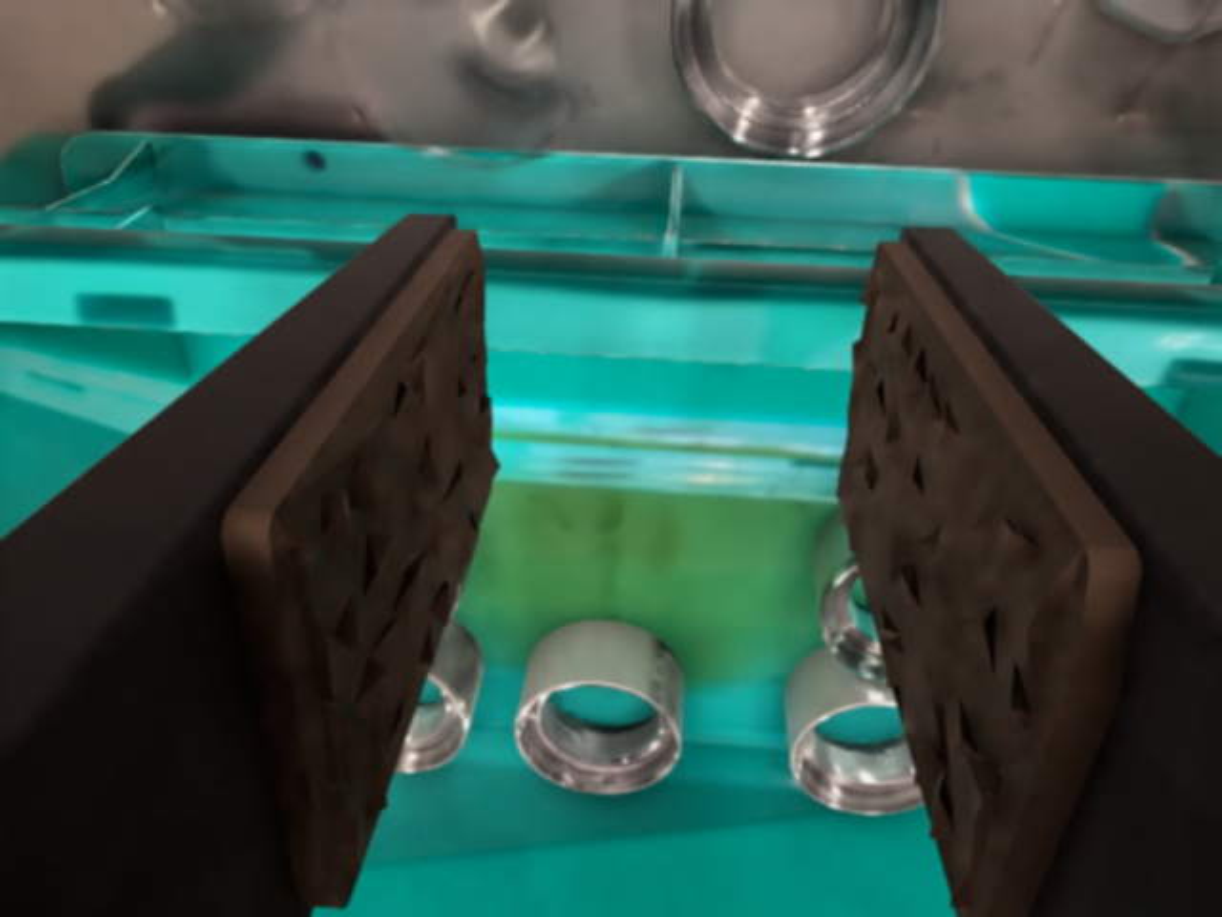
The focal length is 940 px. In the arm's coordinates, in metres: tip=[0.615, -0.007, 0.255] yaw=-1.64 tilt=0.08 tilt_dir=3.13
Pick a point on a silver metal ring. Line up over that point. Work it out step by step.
Silver metal ring: at (583, 753)
Spot straight below the gripper: (675, 11)
Gap right in the image ≈ -0.030 m
Gap up in the image ≈ -0.312 m
Image right, in the arm's axes = (cos(yaw), sin(yaw)) = (cos(-1.64), sin(-1.64)) = (-0.069, -0.998)
Image up, in the arm's axes = (-sin(yaw), cos(yaw)) = (0.998, -0.069)
Move = gap right × image right + gap up × image up = -0.030 × (-0.069, -0.998) + (-0.312) × (0.998, -0.069) = (-0.309, 0.051) m
Target = tip + move = (0.615, -0.007) + (-0.309, 0.051) = (0.306, 0.044) m
Length of the move = √((-0.309)² + 0.051²) = 0.313 m
Lined up before moving (within 0.02 m)? 0.313 ≥ 0.02, so no
